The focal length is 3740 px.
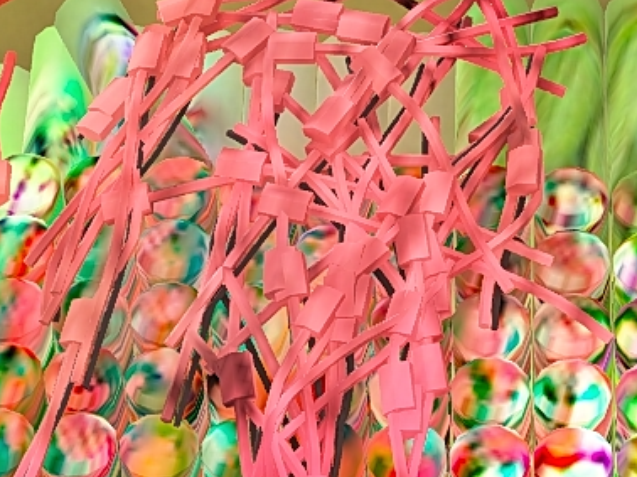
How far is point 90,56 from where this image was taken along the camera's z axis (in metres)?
0.72

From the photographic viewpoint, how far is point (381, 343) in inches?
25.93

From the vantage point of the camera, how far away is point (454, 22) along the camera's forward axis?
68.1 cm

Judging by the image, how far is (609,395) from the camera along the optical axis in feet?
2.13

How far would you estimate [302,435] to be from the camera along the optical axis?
0.62 metres

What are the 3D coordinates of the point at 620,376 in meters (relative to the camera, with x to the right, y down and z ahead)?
(0.054, 0.024, 0.663)

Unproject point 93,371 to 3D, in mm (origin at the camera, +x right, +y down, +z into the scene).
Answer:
(-39, 23, 642)

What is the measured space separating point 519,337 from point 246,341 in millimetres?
51

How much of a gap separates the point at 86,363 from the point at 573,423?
0.09 meters

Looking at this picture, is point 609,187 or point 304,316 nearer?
point 304,316

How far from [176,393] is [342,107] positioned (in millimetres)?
61

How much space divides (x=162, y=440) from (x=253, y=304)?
1.30 inches

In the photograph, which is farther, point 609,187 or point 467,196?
point 609,187

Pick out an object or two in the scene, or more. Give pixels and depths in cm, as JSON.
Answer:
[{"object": "red ties", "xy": [344, 117], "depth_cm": 65.5}]

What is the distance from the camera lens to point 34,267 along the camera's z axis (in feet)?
2.21

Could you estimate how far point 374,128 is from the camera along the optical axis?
661 millimetres

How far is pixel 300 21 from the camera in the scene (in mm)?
678
